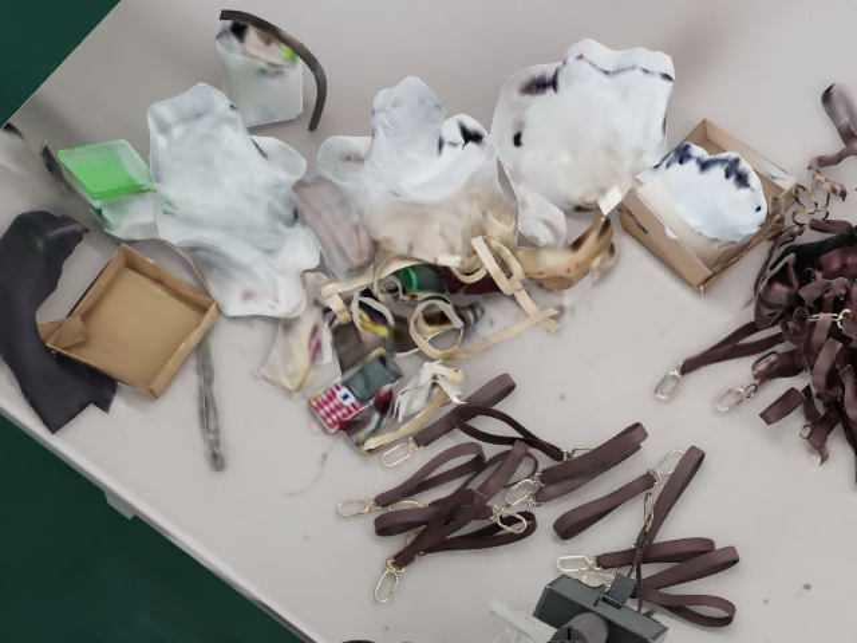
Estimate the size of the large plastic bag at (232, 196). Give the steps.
Actual span ≈ 23.9 cm
Edge pixels: (150, 132), (286, 239)
Span in the image = √((286 − 150)² + (239 − 132)²) = 173 px
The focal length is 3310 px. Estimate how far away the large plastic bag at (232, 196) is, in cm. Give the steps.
Distance = focal length × actual span ÷ span in the image = 3310 × 23.9 ÷ 173 = 457.3 cm
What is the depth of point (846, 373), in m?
4.304
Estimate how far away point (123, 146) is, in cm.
441.4
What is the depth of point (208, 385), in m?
4.415
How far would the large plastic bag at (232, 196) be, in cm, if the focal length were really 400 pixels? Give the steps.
Distance = focal length × actual span ÷ span in the image = 400 × 23.9 ÷ 173 = 55.3 cm
